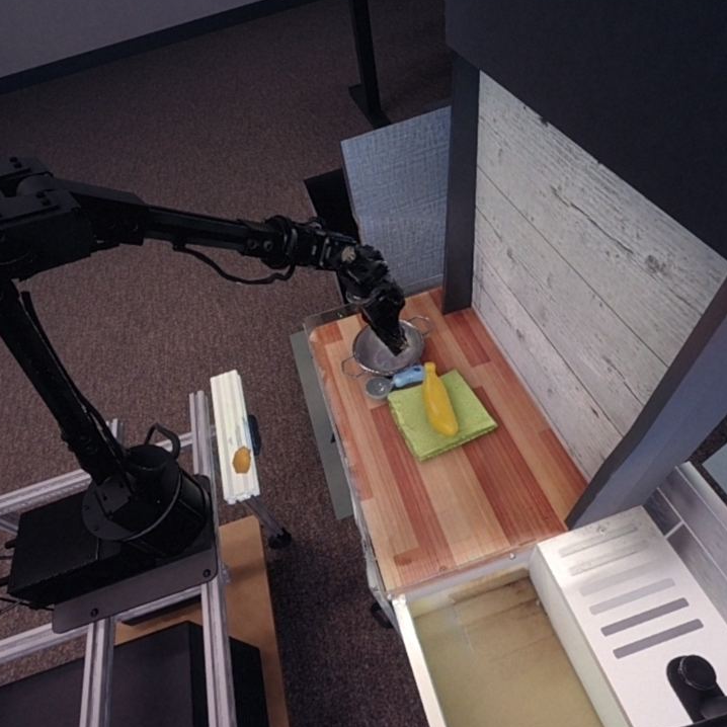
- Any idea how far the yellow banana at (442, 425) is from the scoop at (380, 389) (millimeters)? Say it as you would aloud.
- One hundred fifteen millimetres.
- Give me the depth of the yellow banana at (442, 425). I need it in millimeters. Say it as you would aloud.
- Five hundred forty millimetres.
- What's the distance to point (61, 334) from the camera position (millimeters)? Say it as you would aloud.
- One thousand six hundred thirteen millimetres.
